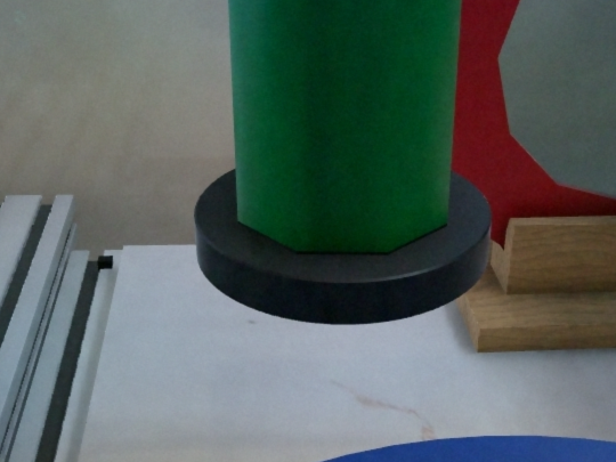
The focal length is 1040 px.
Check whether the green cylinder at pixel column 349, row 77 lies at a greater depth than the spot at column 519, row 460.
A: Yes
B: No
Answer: B: No
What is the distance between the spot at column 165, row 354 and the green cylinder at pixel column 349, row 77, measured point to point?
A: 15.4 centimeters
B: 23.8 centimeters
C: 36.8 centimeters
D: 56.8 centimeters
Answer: C: 36.8 centimeters
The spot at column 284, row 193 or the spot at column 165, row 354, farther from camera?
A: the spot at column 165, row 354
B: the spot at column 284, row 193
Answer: A: the spot at column 165, row 354
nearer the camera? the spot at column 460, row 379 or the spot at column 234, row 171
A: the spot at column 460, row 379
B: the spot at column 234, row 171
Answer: B: the spot at column 234, row 171
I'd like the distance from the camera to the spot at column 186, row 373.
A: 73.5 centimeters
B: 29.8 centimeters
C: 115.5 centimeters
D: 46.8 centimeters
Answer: D: 46.8 centimeters
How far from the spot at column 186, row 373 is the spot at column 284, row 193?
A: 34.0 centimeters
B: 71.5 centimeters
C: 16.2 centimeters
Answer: A: 34.0 centimeters
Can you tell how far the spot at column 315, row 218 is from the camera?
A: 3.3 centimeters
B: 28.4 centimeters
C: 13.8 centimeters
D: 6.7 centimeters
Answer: C: 13.8 centimeters
